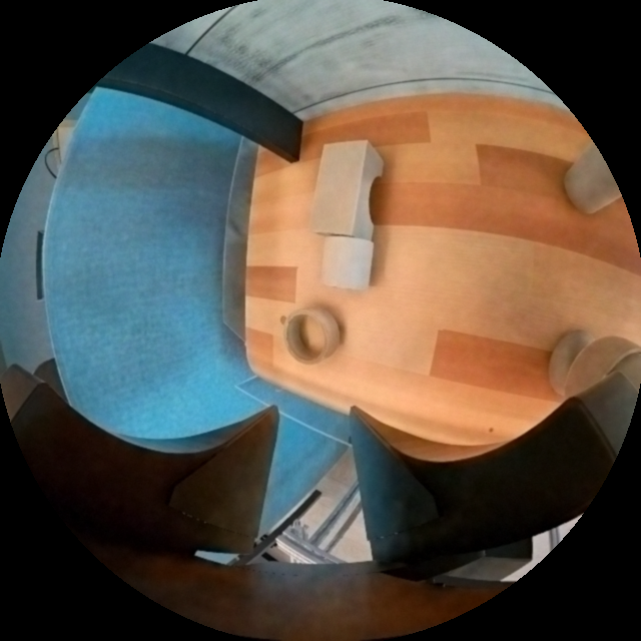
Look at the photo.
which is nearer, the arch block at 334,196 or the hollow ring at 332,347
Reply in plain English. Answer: It looks like the arch block is nearer.
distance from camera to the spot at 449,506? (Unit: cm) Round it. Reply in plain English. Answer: The spot at 449,506 sits about 2 cm away.
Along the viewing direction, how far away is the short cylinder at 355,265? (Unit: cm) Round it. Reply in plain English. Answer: Roughly 12 cm.
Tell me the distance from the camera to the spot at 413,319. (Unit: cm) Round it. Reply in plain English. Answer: I'd estimate 13 cm.
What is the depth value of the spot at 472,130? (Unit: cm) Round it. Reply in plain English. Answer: About 8 cm from the camera.
